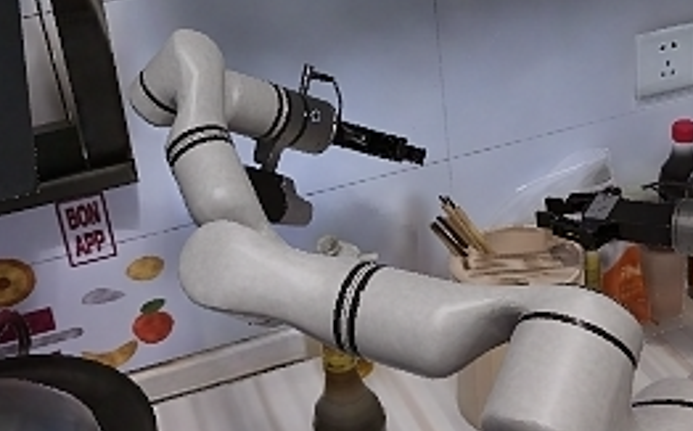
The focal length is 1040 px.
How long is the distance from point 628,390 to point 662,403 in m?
0.050

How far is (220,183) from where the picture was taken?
2.775ft

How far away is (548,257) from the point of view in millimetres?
1210

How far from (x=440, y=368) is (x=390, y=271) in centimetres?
7.9

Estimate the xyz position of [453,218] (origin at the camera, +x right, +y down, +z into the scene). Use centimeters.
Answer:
(12.4, 0.2, 124.6)

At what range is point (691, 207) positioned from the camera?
1076 millimetres

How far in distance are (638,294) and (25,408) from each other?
2.553 feet

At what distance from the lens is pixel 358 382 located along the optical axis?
111.5cm

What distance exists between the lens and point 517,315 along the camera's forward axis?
0.728 meters

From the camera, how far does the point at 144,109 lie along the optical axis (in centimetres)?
91.5

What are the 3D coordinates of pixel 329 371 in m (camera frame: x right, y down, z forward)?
(-0.020, 0.160, 1.104)

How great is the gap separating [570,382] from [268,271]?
0.751ft

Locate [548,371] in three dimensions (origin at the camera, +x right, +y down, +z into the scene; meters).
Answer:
(0.125, 0.096, 0.672)

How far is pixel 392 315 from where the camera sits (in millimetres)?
740

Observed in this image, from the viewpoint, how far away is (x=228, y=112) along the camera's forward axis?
0.951 meters

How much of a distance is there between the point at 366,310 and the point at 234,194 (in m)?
0.165

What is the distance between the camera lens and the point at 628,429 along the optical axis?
691 mm
